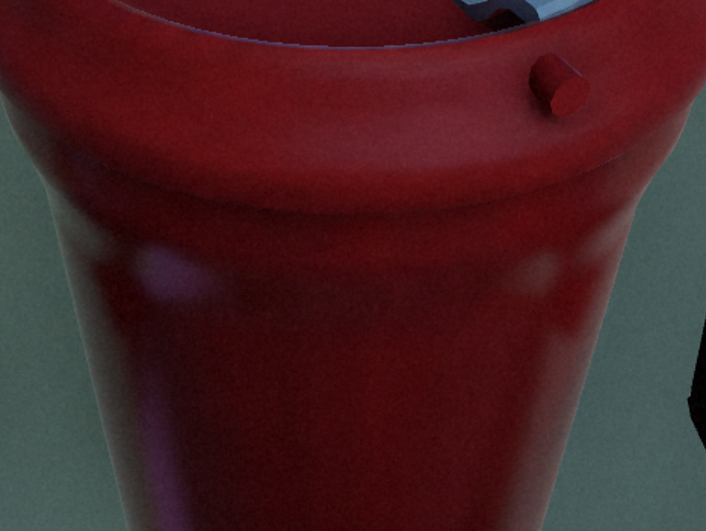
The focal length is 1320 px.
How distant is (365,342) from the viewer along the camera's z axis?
0.473 ft

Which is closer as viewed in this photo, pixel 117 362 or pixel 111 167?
pixel 111 167

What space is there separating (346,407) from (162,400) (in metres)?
0.025

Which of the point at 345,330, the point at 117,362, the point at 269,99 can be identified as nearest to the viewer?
the point at 269,99

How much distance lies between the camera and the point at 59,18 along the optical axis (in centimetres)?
12.8

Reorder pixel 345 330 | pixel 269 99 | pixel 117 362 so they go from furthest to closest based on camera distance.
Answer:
1. pixel 117 362
2. pixel 345 330
3. pixel 269 99

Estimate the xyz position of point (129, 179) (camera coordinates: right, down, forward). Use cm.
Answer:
(-2.2, -0.9, 13.1)

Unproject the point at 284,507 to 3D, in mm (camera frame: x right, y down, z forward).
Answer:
(-9, 30, 168)

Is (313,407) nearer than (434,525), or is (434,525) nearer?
(313,407)

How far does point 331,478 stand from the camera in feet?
0.533

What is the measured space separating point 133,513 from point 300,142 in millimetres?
93

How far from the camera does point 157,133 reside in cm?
12.3

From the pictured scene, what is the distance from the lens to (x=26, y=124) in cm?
14.1

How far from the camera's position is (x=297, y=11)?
5.34 inches

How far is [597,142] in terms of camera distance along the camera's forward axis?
12.7cm

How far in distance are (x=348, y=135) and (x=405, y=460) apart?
0.054 m

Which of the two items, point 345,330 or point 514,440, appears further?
point 514,440

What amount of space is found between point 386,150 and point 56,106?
0.033 m

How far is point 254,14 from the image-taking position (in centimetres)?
13.5

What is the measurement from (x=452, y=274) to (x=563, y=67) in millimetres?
25

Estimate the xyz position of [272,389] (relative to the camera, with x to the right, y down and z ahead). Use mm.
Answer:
(-9, 14, 151)

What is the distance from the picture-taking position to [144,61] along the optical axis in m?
0.123

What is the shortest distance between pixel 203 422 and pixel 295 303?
0.030 metres
